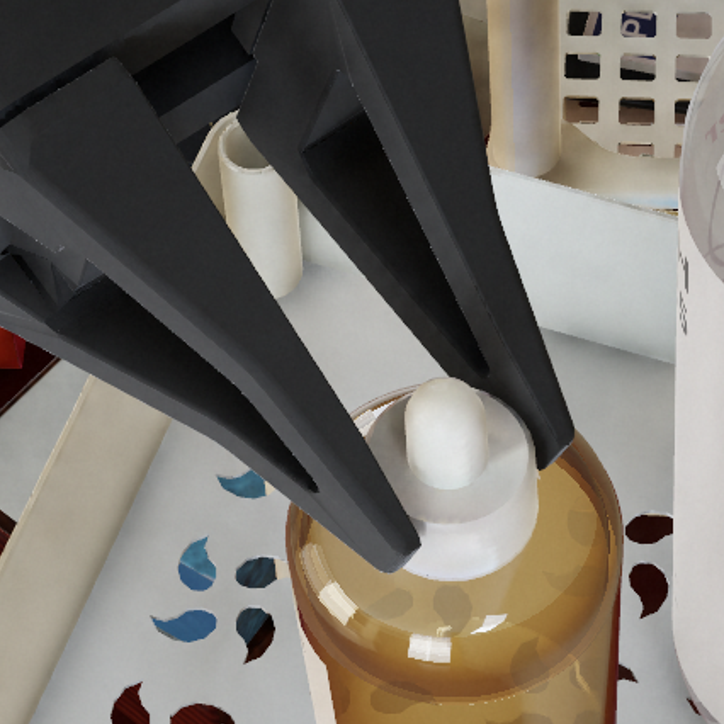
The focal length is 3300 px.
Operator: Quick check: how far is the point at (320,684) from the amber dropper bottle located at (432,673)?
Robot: 3.6 cm
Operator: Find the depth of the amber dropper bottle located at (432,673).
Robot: 45.9 cm
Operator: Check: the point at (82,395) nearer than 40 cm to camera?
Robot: no
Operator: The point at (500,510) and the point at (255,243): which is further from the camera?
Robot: the point at (255,243)
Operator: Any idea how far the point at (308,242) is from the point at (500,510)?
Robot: 24.9 cm
